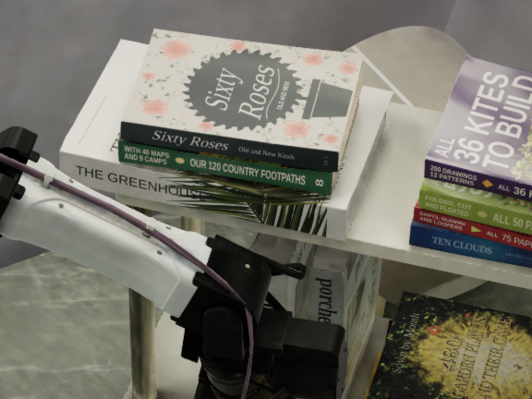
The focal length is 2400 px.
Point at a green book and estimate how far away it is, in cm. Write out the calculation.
Pixel: (498, 216)
Endpoints: (498, 227), (505, 196)
Size in the image = sqrt((505 - 498)^2 + (227 - 196)^2) = 32 px
Real size ≈ 2.8 cm
Depth = focal length * real size / size in the image = 2400 * 2.8 / 32 = 210.0 cm
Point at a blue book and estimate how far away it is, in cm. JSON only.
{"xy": [456, 241], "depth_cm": 210.8}
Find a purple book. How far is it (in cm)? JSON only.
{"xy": [482, 151], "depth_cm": 208.1}
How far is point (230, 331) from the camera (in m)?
2.07
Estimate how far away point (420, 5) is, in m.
2.73
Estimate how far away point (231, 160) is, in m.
2.12
